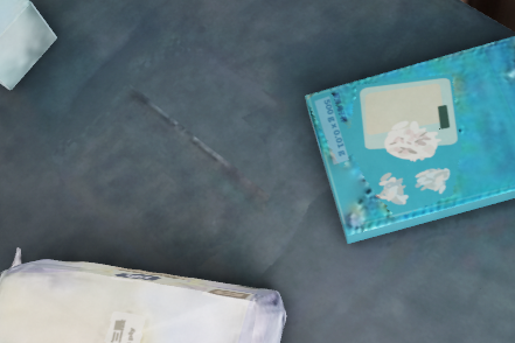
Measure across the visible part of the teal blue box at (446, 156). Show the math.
True size ≈ 13.2 cm
Endpoints: (419, 63), (462, 212)
Size in pixels = √((462 − 419)² + (212 − 63)²) = 155 px
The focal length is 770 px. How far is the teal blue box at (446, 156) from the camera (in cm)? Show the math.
Distance from the camera = focal length × true size ÷ size in pixels = 770 × 13.2 ÷ 155 = 65.6 cm
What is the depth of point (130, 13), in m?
0.763
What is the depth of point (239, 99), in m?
0.705
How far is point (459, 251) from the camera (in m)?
0.618
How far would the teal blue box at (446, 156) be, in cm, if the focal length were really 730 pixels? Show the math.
Distance from the camera = focal length × true size ÷ size in pixels = 730 × 13.2 ÷ 155 = 62.2 cm
